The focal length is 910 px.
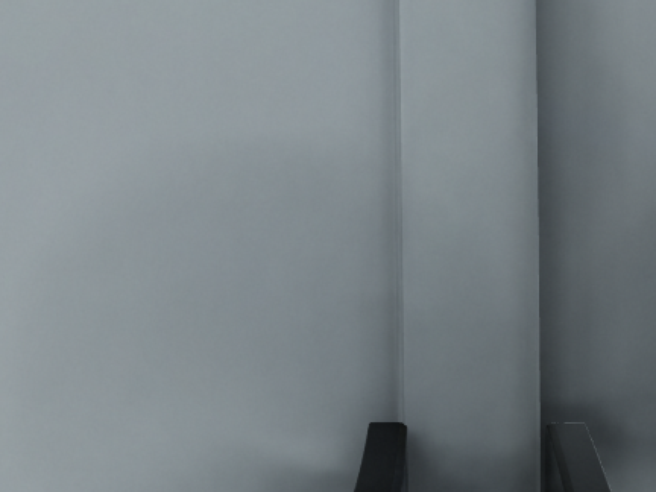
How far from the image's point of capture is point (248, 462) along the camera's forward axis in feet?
0.55

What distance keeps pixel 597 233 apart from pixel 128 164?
3.81 inches

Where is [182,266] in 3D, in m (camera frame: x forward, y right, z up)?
(0.165, -0.025, -0.003)

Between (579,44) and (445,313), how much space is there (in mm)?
71

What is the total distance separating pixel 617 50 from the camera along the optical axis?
18.4 cm

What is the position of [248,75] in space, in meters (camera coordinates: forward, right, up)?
(0.159, -0.013, 0.030)

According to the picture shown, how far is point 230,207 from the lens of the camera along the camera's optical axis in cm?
16.2

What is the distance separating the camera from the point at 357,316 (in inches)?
6.32

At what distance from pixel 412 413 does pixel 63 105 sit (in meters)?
0.08

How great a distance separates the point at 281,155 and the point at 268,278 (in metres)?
0.02

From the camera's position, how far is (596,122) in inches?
7.37

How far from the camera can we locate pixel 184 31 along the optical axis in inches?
6.30

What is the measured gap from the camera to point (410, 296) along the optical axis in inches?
6.05

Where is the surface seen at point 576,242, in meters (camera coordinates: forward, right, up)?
(0.192, 0.054, 0.001)

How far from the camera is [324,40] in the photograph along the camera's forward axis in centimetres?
15.6

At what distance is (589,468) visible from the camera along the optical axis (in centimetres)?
13.5

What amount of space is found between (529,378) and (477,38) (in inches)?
2.26
